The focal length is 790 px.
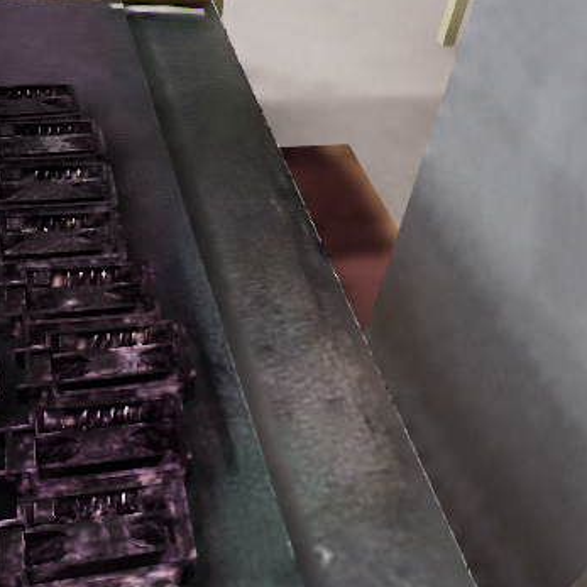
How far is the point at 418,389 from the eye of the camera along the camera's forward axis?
0.324 metres

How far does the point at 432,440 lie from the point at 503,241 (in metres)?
0.100

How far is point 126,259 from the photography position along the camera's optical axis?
188 mm

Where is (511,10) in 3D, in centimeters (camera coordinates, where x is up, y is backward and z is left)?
(8.5, -23.6, -6.5)

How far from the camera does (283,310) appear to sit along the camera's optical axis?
0.198 m

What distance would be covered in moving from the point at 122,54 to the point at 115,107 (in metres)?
0.032

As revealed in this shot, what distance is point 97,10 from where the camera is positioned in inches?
11.14

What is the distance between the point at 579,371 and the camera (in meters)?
0.234

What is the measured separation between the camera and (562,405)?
0.243 metres

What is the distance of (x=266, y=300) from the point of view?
19.9 cm

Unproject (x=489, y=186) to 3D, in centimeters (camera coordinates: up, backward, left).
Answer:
(3.5, -25.9, -6.5)

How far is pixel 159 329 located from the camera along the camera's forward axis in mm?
173

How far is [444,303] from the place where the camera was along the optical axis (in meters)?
0.296

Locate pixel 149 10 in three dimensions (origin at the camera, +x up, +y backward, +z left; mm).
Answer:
(105, -292, 53)

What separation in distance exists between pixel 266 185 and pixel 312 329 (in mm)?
58

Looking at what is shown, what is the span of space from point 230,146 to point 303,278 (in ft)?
0.198
